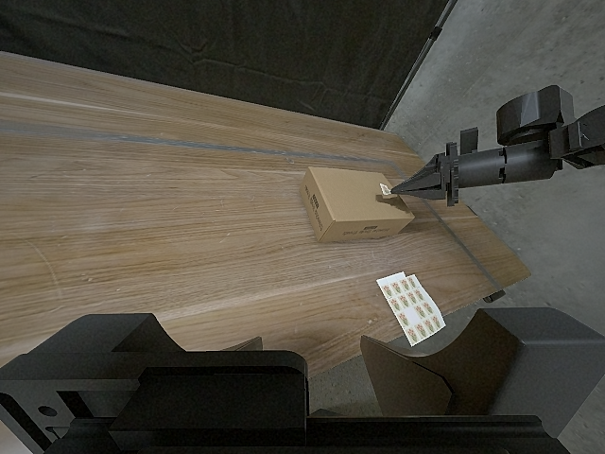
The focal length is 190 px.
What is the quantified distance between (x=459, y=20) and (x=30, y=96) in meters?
1.226

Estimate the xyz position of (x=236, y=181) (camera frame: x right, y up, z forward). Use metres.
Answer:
(-0.137, 0.096, 0.403)

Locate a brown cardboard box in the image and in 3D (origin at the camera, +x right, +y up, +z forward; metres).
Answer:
(356, 194), at (0.109, 0.065, 0.387)

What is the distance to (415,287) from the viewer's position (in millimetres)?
381

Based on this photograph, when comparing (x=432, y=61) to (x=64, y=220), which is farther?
(x=432, y=61)

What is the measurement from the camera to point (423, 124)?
32.38 inches

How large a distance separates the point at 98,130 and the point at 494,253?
1.002 m

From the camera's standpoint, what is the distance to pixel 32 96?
1.189ft

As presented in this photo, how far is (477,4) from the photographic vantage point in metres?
0.645

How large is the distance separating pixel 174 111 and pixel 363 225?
528 millimetres

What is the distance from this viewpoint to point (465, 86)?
2.256 ft

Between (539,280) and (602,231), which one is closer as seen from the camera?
(602,231)

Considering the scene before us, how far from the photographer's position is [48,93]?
38.1 centimetres

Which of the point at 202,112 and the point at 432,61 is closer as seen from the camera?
the point at 202,112

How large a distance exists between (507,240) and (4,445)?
1.008 m

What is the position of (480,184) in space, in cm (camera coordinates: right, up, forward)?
(29.2, 6.9, 31.7)

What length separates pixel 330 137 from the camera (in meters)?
0.672

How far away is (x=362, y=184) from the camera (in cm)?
41.6
